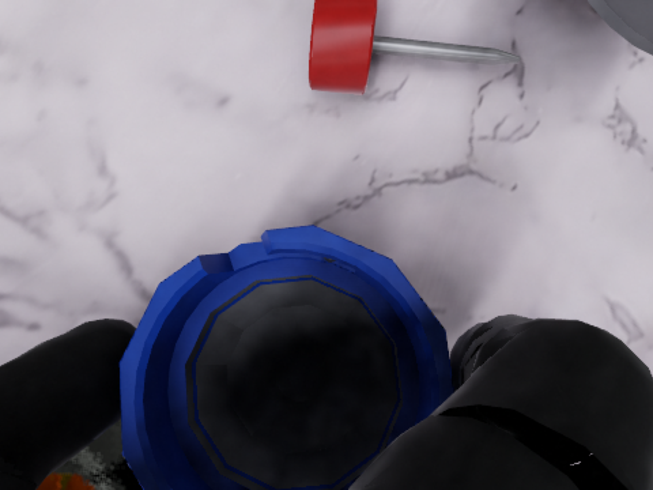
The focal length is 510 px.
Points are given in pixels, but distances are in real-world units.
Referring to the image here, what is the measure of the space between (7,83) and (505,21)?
173 mm

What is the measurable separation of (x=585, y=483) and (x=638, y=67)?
15.7 centimetres

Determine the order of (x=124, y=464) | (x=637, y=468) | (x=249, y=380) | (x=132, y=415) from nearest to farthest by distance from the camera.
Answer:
(x=637, y=468) < (x=132, y=415) < (x=249, y=380) < (x=124, y=464)

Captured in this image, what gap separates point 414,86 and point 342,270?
3.55 inches

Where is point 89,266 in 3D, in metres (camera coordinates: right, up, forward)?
(-0.081, -0.007, 0.171)

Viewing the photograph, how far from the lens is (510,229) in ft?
0.563

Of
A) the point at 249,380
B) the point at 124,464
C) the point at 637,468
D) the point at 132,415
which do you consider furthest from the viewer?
the point at 124,464

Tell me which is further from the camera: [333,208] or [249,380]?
[333,208]

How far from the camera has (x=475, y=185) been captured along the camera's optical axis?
0.172 metres

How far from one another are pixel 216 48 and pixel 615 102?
0.137m

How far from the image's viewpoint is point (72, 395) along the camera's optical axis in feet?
0.289

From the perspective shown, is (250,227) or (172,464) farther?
(250,227)

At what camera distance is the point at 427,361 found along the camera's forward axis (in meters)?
0.094

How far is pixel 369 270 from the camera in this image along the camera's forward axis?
0.096 metres

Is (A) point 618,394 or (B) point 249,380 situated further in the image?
(B) point 249,380

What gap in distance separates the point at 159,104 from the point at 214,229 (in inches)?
1.85

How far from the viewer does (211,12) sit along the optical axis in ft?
0.573

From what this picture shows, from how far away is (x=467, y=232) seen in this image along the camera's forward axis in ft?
0.562

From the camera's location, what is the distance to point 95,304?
0.171 m

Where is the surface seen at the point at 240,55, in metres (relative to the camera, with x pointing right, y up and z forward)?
(-0.030, 0.065, 0.174)

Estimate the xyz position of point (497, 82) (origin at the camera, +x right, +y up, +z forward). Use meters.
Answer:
(0.058, 0.055, 0.173)

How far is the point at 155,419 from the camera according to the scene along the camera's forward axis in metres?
0.098

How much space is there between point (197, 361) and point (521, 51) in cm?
14.6
